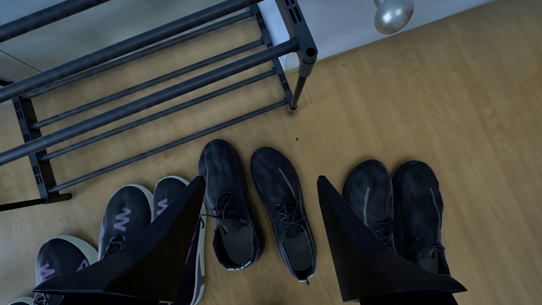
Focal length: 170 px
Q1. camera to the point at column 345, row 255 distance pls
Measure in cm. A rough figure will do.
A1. 9 cm from the camera.

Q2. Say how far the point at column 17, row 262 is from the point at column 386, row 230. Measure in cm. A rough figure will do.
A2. 82 cm

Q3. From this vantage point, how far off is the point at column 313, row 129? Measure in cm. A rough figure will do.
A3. Its depth is about 40 cm.

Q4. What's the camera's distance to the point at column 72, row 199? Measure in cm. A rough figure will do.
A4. Roughly 39 cm from the viewpoint.

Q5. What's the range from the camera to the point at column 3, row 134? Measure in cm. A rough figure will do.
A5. I'd say 40 cm.

